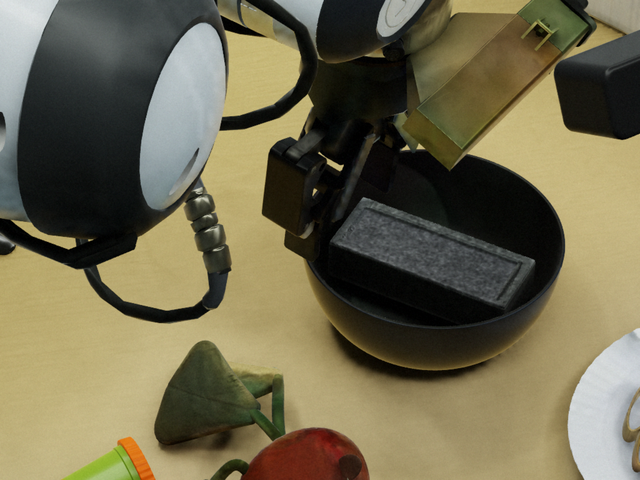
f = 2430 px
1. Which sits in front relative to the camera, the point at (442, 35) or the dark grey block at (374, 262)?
The point at (442, 35)
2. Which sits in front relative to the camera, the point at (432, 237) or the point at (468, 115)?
The point at (468, 115)
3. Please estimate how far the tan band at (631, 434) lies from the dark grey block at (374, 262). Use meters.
0.20m
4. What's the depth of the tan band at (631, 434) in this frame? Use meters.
1.51m
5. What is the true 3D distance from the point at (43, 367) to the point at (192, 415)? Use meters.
0.13m
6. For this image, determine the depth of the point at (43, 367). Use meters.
1.56m
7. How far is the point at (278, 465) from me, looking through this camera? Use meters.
1.40m
